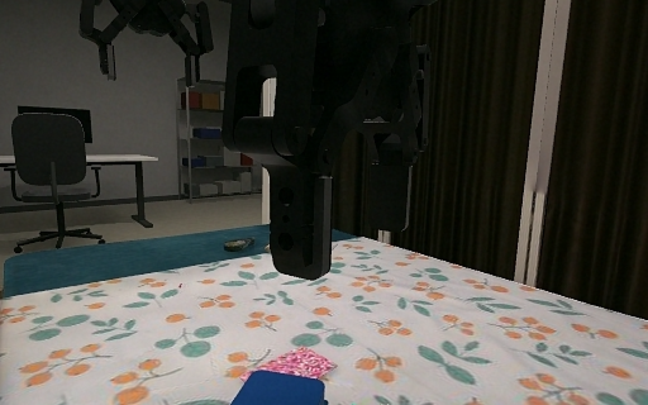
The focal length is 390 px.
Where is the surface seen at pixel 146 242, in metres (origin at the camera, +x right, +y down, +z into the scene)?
(-0.395, 0.089, 0.863)

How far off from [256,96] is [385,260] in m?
0.68

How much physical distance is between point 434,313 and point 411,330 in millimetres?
68

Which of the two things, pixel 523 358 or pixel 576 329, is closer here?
pixel 523 358

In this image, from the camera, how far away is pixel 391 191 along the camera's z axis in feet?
0.72

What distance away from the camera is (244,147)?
0.12 meters

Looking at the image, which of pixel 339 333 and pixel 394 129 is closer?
pixel 394 129

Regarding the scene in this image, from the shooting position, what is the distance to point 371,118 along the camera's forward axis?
164 mm

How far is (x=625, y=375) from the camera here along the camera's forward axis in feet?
1.32

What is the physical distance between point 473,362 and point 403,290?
0.20 m

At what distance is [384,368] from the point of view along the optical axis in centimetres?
40.2

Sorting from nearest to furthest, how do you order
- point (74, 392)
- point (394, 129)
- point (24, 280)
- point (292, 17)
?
point (292, 17), point (394, 129), point (74, 392), point (24, 280)

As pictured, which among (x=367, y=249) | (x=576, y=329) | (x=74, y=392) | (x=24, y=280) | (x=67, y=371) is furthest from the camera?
(x=367, y=249)

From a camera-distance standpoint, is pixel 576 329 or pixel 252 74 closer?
pixel 252 74

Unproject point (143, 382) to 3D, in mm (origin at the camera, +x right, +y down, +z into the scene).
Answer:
(-172, 172, 371)

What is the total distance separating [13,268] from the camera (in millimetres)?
676

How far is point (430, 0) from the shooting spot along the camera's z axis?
17.3cm

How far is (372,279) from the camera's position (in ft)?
2.17

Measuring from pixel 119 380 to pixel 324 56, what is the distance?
1.231ft

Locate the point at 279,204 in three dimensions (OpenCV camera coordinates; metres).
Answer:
(-0.016, 0.001, 0.135)

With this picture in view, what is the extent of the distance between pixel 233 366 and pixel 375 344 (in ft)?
0.53

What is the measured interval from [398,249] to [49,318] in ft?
2.04

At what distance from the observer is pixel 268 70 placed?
0.383 feet
